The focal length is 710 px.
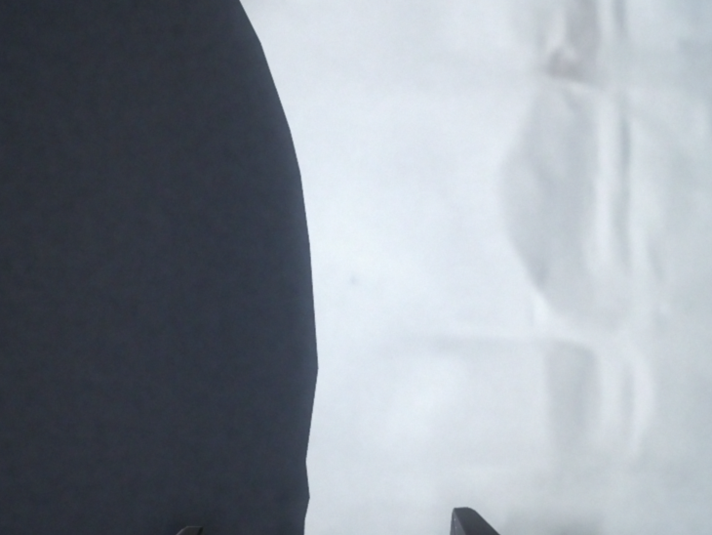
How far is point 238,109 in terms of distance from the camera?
0.412 feet

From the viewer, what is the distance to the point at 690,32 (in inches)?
5.02

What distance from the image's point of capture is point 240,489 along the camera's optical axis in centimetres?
12.0

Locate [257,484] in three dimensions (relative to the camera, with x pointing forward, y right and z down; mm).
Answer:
(121, -17, 38)

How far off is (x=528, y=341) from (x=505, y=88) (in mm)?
44

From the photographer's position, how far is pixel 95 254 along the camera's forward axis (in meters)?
0.12

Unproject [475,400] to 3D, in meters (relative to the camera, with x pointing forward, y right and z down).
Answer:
(0.121, 0.020, 0.023)

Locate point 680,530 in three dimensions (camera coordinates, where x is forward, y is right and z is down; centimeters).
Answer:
(12.1, 5.5, 4.5)

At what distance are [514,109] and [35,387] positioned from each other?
9.6cm

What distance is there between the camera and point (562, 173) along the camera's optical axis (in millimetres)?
125

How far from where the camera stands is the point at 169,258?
0.12 metres

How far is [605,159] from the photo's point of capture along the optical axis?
4.93 inches

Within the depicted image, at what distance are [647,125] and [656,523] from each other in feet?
0.23

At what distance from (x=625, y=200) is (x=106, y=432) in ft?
0.32

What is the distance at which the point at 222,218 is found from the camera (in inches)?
4.88

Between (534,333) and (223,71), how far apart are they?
0.07m

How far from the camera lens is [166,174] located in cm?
12.4

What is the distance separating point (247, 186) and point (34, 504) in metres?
0.07
